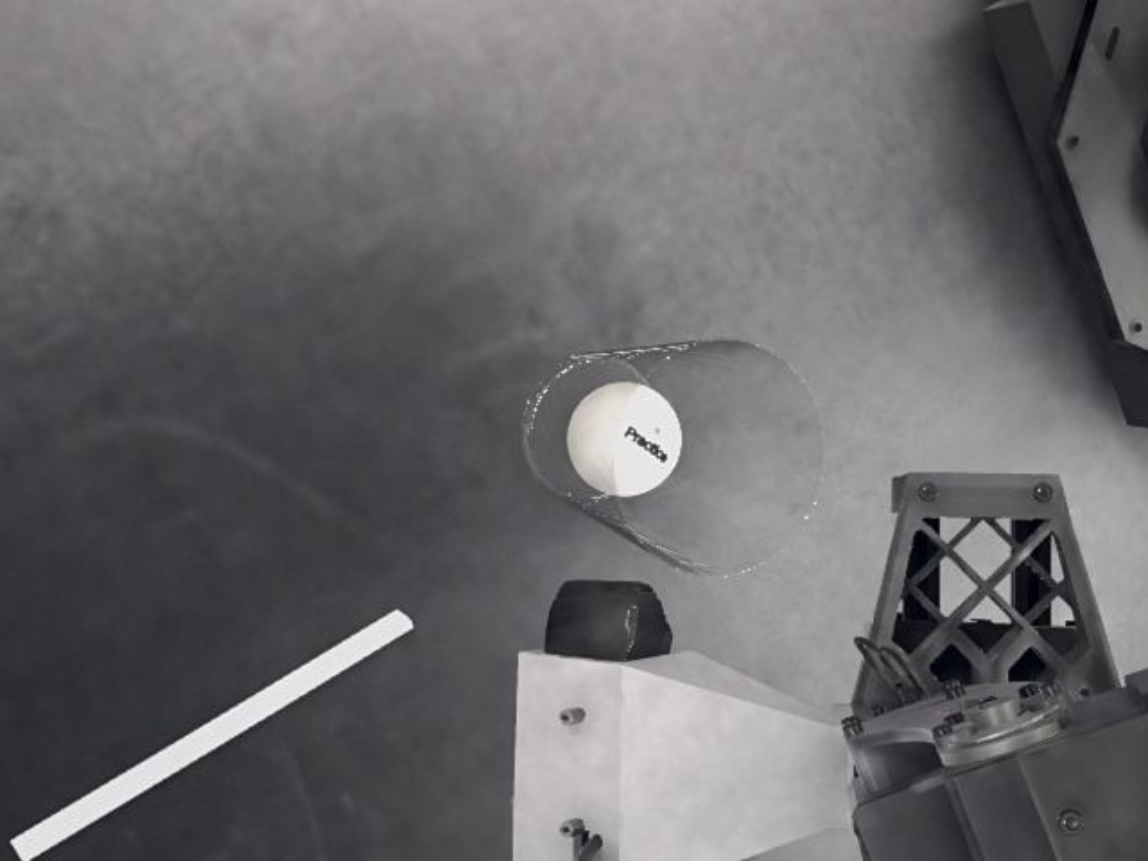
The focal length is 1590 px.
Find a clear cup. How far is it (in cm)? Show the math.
Location: (704, 519)
Edge pixels: (621, 536), (739, 339)
Apparent size = √((739 - 621)² + (536 - 339)²) = 230 px
Actual size ≈ 7.1 cm
Distance from the camera = focal length · actual size / apparent size = 1590 · 7.1 / 230 = 49.1 cm
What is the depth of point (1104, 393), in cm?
67.4
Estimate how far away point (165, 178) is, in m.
0.503
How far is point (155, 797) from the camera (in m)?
0.521
